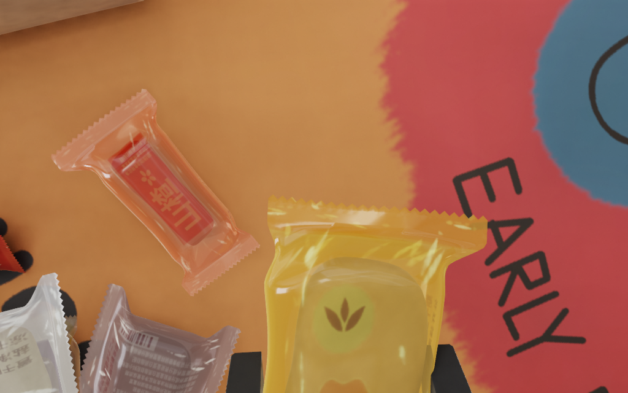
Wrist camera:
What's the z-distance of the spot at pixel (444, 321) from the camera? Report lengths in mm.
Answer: 321
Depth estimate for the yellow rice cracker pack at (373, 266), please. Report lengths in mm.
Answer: 164
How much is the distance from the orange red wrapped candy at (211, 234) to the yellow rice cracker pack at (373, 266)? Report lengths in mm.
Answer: 134
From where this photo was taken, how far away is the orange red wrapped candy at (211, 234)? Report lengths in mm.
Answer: 287
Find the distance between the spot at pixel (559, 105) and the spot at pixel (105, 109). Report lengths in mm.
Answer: 184
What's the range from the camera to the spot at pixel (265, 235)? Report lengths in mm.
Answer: 311
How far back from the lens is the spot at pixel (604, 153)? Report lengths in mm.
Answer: 309
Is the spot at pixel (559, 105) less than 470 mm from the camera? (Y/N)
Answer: Y
